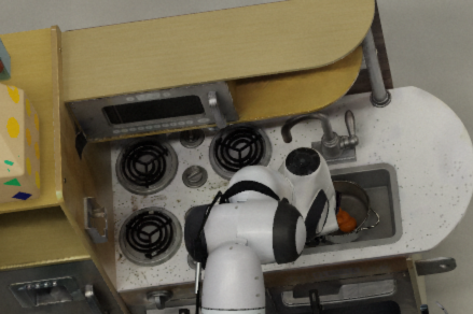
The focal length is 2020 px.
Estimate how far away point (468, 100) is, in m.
4.913
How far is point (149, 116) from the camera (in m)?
4.014
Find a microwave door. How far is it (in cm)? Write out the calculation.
Position in the image: (102, 118)
Edges: (79, 124), (233, 103)
Size in pixels = √((233 - 79)² + (124 - 103)²) = 155 px
True size ≈ 31.0 cm
Depth = focal length × true size / size in pixels = 2020 × 31.0 / 155 = 404.0 cm
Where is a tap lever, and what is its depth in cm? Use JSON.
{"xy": [355, 142], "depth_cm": 421.3}
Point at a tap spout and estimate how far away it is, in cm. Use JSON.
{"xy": [306, 116], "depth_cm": 408.6}
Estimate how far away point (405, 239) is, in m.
4.166
